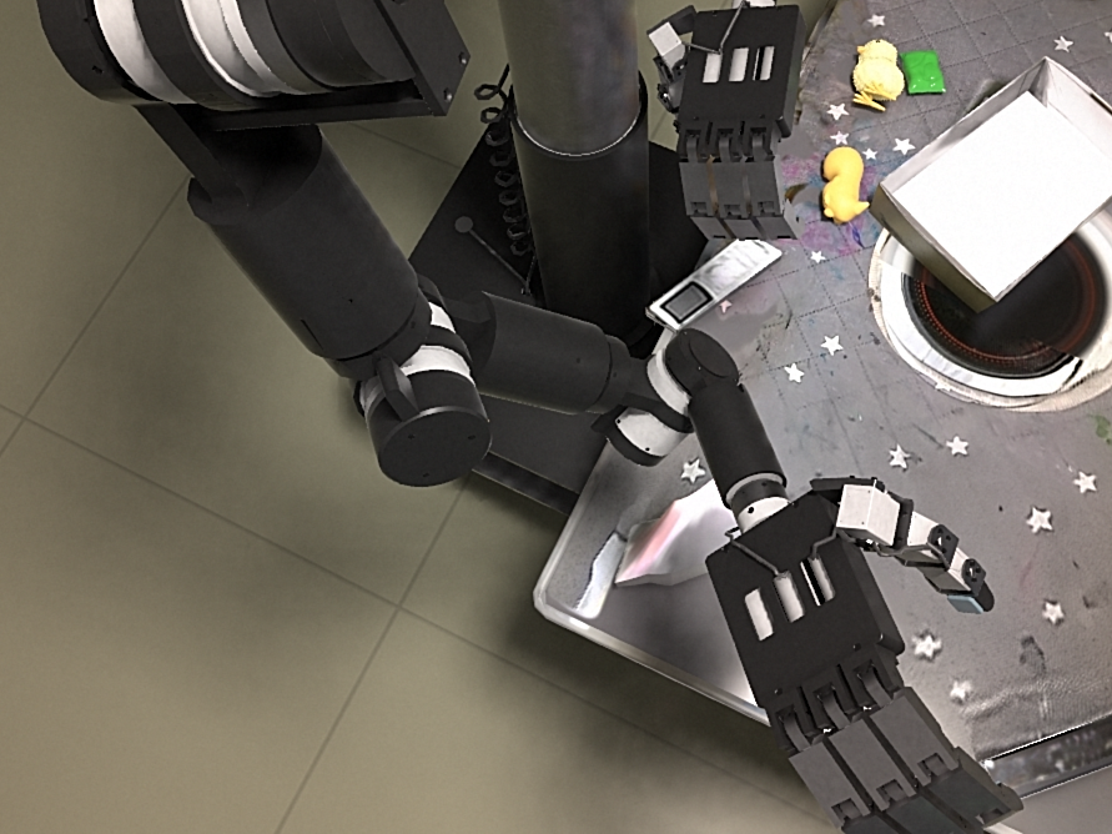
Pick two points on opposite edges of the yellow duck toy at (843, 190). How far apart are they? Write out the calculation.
Actual span ≈ 9.4 cm
Opposite edges: (838, 147), (847, 220)
Span in pixels = √((847 - 838)² + (220 - 147)²) = 74 px
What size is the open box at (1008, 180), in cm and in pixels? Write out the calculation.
Actual span ≈ 29.3 cm
Opposite edges: (917, 259), (1103, 100)
Span in pixels = √((1103 - 917)² + (259 - 100)²) = 245 px
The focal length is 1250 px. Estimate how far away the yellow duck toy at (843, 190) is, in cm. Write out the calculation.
Depth = focal length × actual span / span in pixels = 1250 × 9.4 / 74 = 158.8 cm
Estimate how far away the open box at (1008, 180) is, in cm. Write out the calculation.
Depth = focal length × actual span / span in pixels = 1250 × 29.3 / 245 = 149.5 cm
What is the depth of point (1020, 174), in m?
1.532
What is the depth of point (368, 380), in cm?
80.1
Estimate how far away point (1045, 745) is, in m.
1.270
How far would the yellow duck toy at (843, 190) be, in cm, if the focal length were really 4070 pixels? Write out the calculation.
Depth = focal length × actual span / span in pixels = 4070 × 9.4 / 74 = 517.0 cm
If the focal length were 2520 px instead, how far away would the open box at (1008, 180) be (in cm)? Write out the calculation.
Depth = focal length × actual span / span in pixels = 2520 × 29.3 / 245 = 301.4 cm
